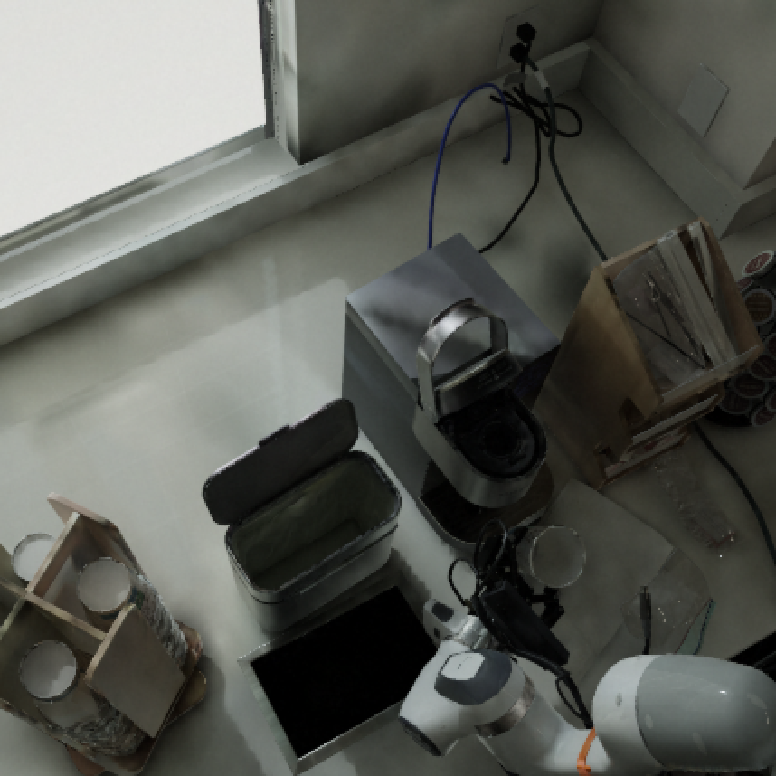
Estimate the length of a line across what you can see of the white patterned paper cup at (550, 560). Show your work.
Real size ≈ 9.3 cm
Edges: (550, 526), (550, 587)
Apparent size = 587 - 526 = 61 px
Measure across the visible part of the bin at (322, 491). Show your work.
Real size ≈ 24.6 cm
Edges: (228, 557), (384, 473)
Apparent size = √((384 - 228)² + (557 - 473)²) = 177 px
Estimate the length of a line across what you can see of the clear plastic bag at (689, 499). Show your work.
Real size ≈ 17.4 cm
Edges: (658, 455), (727, 551)
Apparent size = √((727 - 658)² + (551 - 455)²) = 118 px
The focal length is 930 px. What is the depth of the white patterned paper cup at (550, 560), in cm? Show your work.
Depth = focal length · real size / apparent size = 930 · 9.3 / 61 = 141.8 cm
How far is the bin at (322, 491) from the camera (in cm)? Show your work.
Depth = focal length · real size / apparent size = 930 · 24.6 / 177 = 129.3 cm
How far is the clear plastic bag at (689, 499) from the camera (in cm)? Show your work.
Depth = focal length · real size / apparent size = 930 · 17.4 / 118 = 137.1 cm
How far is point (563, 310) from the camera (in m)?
1.64
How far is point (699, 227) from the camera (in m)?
1.22
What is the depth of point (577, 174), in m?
1.77
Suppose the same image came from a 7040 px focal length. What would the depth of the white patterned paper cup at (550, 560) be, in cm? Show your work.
Depth = focal length · real size / apparent size = 7040 · 9.3 / 61 = 1073.3 cm
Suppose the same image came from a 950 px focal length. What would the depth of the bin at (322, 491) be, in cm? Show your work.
Depth = focal length · real size / apparent size = 950 · 24.6 / 177 = 132.0 cm
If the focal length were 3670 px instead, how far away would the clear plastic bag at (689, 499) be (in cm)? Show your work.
Depth = focal length · real size / apparent size = 3670 · 17.4 / 118 = 541.2 cm
